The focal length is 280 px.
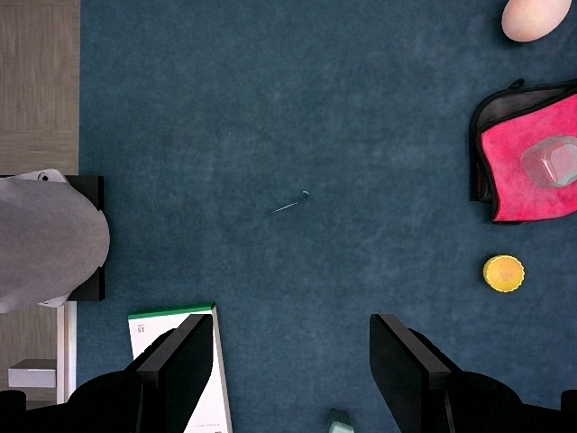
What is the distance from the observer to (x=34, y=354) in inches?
45.73

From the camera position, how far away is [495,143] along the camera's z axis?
1.149 feet

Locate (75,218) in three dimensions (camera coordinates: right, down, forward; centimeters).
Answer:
(-26.1, 0.3, 34.0)

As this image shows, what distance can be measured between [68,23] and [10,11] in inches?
9.52

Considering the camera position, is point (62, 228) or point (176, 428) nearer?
point (176, 428)

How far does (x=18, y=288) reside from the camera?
288 millimetres

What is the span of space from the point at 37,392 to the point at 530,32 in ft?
6.064

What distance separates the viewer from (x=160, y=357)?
0.220ft

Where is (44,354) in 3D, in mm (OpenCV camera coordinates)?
(-1019, 578, 1161)

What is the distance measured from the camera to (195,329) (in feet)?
0.270

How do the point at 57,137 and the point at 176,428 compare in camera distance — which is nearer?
the point at 176,428

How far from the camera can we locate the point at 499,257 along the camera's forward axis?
35.4cm

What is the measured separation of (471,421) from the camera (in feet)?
0.150

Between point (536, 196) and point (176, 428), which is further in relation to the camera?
point (536, 196)

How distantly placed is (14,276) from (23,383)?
0.292 meters

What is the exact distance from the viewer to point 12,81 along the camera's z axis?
113.2 centimetres

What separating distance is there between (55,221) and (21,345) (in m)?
1.317
